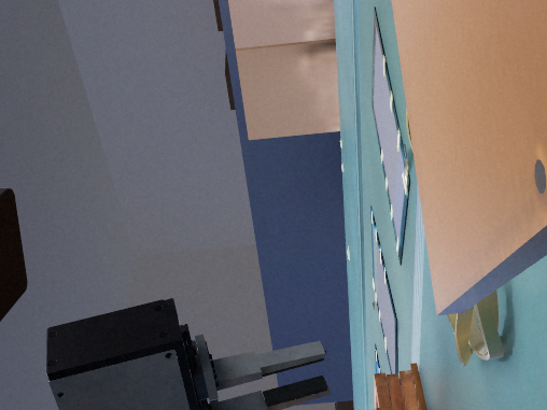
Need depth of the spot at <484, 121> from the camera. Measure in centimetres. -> about 10.7 centimetres
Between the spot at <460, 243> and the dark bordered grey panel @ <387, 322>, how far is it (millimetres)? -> about 833 millimetres
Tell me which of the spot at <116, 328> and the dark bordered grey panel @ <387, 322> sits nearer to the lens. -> the spot at <116, 328>
